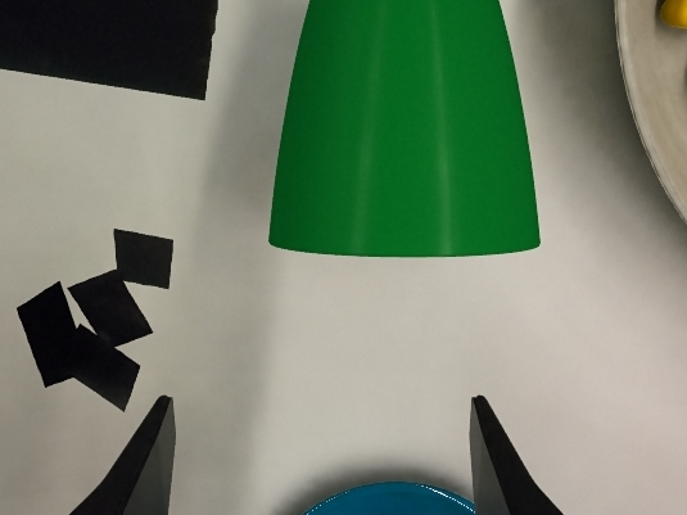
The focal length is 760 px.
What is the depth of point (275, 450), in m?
0.275
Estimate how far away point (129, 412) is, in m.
0.270
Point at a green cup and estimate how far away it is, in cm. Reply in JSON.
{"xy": [415, 181], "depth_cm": 18.3}
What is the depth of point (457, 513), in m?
0.272
